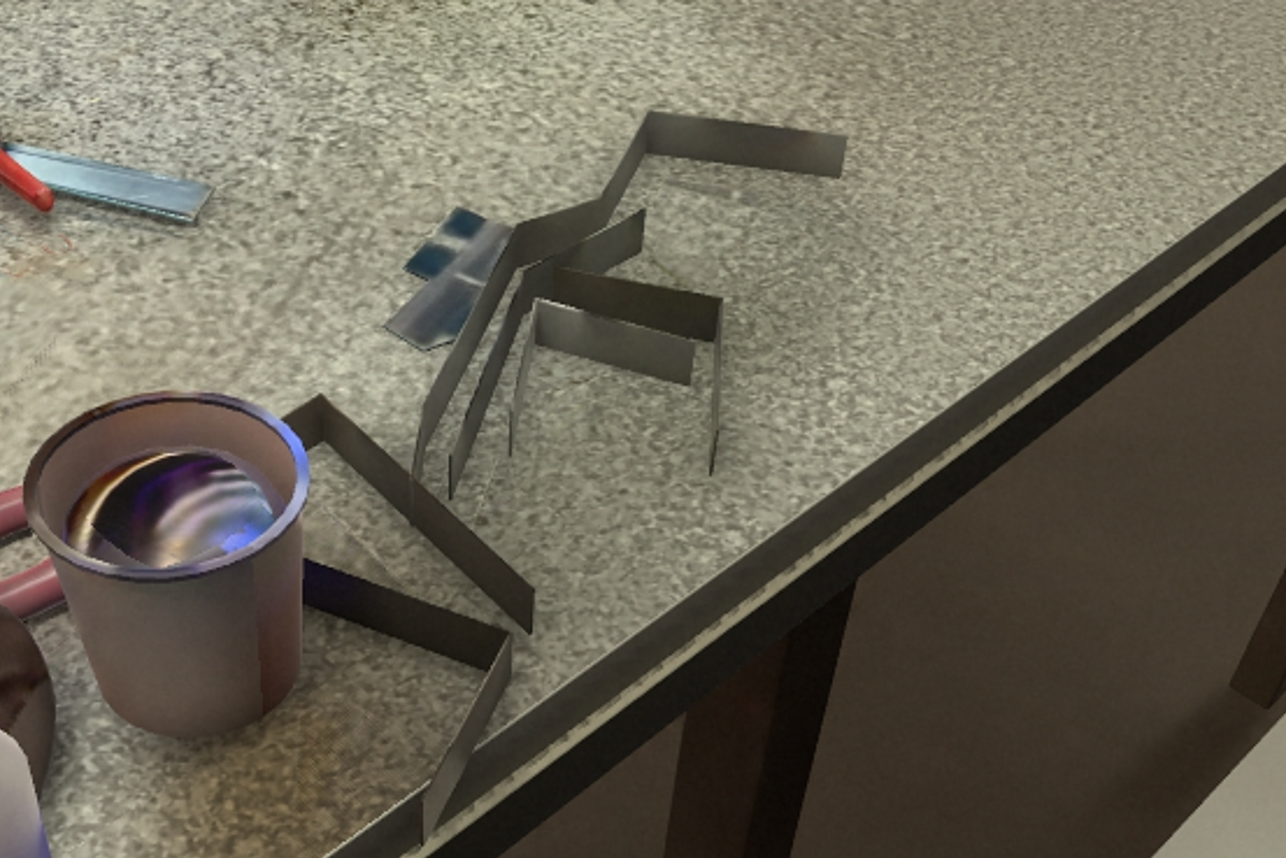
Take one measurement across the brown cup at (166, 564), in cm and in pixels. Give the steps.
True span ≈ 11.3 cm
Endpoints: (166, 390), (166, 737)
Span in the image = 737 - 390 = 347 px
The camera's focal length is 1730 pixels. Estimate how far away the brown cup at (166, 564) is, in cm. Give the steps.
Depth = focal length · true span / span in the image = 1730 · 11.3 / 347 = 56.3 cm
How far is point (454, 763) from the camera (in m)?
0.549
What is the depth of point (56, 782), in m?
0.551
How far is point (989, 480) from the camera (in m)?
2.138
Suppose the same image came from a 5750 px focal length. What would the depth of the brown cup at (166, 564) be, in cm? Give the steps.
Depth = focal length · true span / span in the image = 5750 · 11.3 / 347 = 187.2 cm
